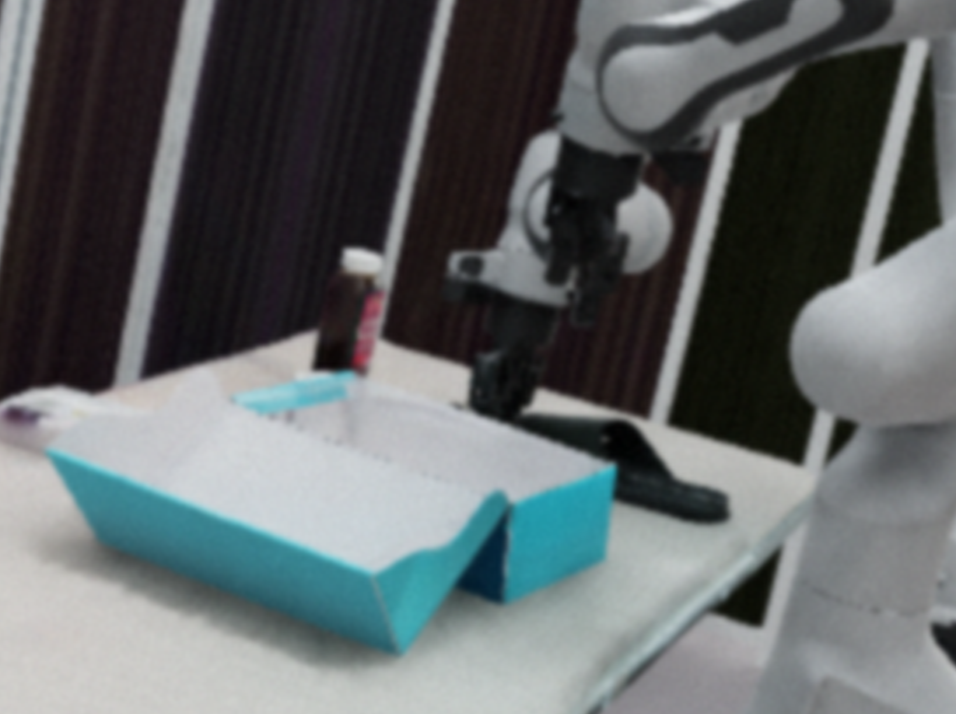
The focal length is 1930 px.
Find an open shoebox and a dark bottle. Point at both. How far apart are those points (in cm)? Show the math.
Open shoebox: pixel (404, 505), depth ≈ 168.2 cm
Dark bottle: pixel (351, 288), depth ≈ 223.9 cm
Difference in the image plane ≈ 25.7 cm
Depth difference = 223.9 − 168.2 = 55.7 cm
Distance = √(difference in the image plane² + depth difference²) = √(25.7² + 55.7²) = 61.3 cm
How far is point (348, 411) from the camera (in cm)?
199.6
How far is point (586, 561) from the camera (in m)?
1.861
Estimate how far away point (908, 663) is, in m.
1.462
